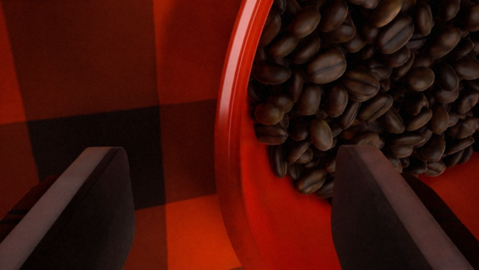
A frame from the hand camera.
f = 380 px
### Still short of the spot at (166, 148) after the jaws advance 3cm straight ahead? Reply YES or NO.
YES.

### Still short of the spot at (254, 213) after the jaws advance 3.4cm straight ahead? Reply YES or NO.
NO.

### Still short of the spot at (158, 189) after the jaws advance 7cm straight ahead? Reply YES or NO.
NO.

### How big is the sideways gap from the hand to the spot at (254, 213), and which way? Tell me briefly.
Just about 0.6cm to the right.

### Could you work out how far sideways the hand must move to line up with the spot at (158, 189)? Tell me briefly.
2.8cm to the left, approximately.

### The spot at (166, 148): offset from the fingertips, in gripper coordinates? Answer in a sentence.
The TCP reaches the spot at (166, 148) after a tool-frame translation of 2.4cm to the left, 1.7cm down and 5.3cm forward.

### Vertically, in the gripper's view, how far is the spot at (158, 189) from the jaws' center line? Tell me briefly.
About 3.3cm down.

